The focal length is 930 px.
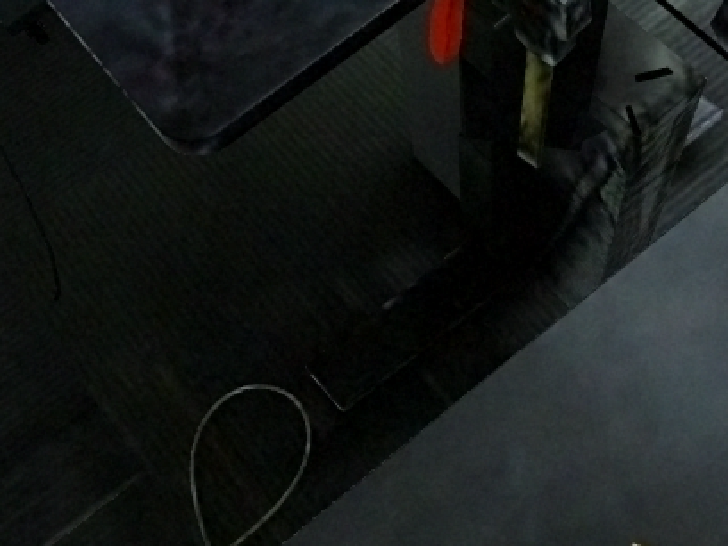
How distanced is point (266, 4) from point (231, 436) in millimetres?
786

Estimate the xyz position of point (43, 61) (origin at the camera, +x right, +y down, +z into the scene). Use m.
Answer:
(-0.481, -0.318, 1.400)

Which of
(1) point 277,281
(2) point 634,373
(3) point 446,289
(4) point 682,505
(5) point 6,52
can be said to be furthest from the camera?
(5) point 6,52

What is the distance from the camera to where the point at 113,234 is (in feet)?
4.142

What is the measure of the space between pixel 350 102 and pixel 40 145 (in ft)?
1.480

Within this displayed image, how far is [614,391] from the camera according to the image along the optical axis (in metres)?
0.339

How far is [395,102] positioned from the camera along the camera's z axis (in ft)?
4.257

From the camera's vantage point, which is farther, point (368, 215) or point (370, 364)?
point (368, 215)

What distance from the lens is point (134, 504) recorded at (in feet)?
3.630

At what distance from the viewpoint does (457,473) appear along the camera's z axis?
0.333 meters

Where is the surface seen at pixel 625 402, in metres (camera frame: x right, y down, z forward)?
(0.094, 0.047, 0.337)

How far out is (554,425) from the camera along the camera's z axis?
0.336 meters

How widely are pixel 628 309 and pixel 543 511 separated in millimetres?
83

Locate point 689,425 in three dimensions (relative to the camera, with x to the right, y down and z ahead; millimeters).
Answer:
(115, 54, 331)

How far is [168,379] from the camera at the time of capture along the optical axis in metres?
1.167

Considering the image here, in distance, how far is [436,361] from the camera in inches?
44.76

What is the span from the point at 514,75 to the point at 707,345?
47.5cm

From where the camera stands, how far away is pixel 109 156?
131.6 cm

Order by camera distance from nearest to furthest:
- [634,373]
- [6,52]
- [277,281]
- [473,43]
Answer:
[634,373] < [473,43] < [277,281] < [6,52]

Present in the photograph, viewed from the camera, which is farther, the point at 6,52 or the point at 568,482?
the point at 6,52

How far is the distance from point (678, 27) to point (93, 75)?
33.03 inches

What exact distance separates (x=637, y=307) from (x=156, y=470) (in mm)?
876

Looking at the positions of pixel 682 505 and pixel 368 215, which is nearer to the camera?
pixel 682 505
